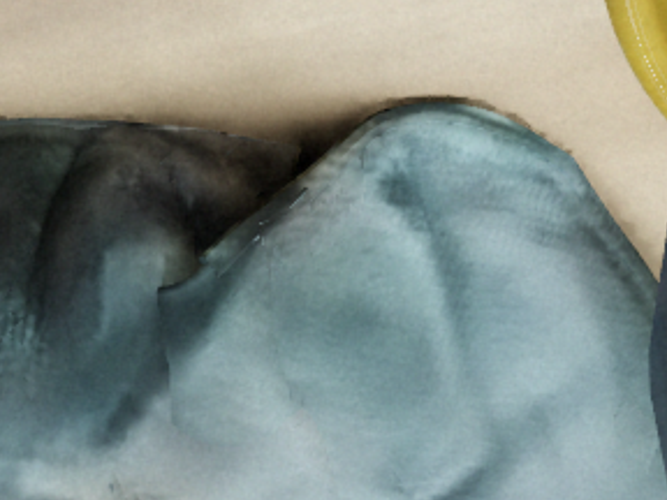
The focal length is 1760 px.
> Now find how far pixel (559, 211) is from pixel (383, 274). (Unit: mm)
about 34 millimeters
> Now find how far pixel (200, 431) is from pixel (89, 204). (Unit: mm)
about 43 millimeters
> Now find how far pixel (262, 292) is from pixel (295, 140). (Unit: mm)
about 30 millimeters
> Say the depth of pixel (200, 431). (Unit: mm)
about 298 millimeters
